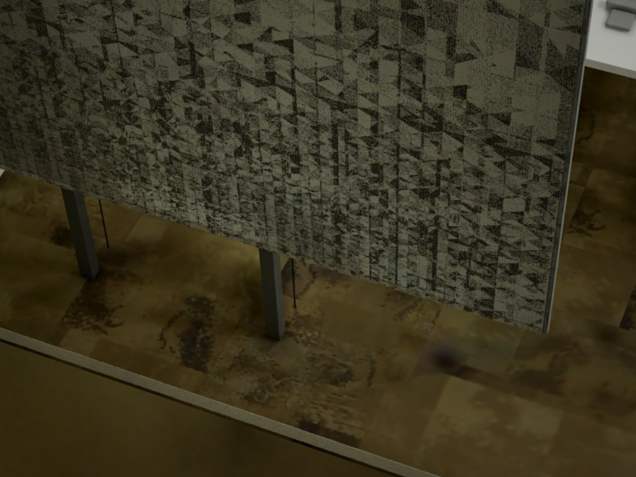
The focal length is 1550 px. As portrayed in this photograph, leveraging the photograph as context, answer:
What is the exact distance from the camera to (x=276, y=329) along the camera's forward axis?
176.85 inches

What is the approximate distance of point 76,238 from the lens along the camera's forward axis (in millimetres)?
4574

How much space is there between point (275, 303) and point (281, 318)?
0.090 meters

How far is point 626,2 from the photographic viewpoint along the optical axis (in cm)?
429.1

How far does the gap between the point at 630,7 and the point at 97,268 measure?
1.746 meters

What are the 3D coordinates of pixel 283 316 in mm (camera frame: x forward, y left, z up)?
(4498, 99, -225)

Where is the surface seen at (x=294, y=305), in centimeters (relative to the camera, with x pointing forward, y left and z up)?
(453.6, 6.8, -19.5)

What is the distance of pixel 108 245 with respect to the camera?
471.3 centimetres

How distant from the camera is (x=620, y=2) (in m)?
4.292

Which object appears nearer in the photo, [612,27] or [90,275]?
[612,27]

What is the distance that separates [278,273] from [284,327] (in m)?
0.258

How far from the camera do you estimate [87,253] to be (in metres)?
4.613

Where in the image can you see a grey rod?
(631,8)

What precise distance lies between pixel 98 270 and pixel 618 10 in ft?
5.637

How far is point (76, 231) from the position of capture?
4546mm

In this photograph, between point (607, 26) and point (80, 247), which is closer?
point (607, 26)

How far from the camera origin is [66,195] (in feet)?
14.545
